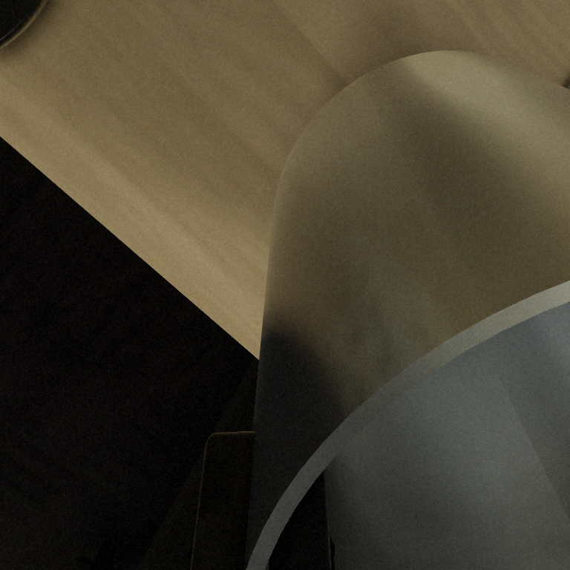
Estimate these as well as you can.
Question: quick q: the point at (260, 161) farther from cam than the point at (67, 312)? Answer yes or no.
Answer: no

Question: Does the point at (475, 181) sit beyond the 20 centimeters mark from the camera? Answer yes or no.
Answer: no

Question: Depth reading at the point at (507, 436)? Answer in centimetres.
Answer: around 17.1 centimeters

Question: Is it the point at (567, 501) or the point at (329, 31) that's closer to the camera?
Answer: the point at (567, 501)

